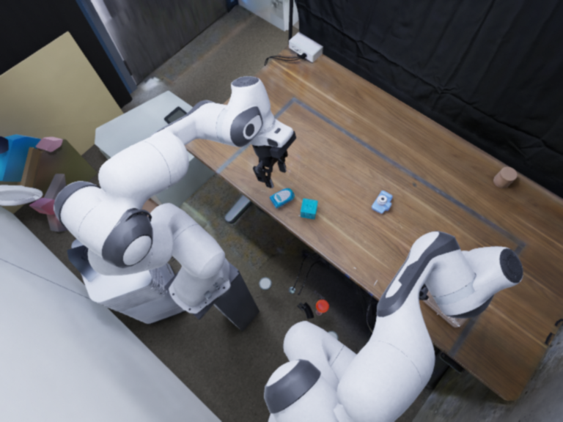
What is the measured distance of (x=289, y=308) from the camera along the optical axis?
224.5 cm

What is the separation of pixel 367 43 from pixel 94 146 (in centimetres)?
190.5

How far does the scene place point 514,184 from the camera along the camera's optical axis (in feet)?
5.031

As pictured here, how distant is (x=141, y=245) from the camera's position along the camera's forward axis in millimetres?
773

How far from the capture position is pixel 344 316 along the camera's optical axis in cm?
221.5

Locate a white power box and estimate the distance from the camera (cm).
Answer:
(315, 50), 177.1 cm

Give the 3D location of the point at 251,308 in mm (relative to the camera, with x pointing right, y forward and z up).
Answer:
(-150, 2014, -484)

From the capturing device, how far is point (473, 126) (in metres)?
1.648

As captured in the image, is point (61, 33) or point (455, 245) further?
point (61, 33)

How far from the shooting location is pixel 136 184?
2.531ft

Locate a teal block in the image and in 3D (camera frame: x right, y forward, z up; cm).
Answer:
[311,207], at (10.7, 146.8, 1.2)

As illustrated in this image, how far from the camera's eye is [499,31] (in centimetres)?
135.9

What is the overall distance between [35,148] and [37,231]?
55.6 centimetres

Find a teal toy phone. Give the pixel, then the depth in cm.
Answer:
[277,200], 151.0 cm

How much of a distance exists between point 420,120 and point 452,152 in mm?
185

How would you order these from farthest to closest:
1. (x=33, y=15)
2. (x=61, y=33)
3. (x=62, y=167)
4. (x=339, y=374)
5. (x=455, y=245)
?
1. (x=62, y=167)
2. (x=61, y=33)
3. (x=33, y=15)
4. (x=339, y=374)
5. (x=455, y=245)

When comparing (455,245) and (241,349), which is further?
(241,349)

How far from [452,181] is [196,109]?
101.9 cm

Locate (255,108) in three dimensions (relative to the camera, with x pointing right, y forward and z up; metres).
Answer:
(-0.064, 1.005, 0.254)

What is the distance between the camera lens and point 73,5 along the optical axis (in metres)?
2.133
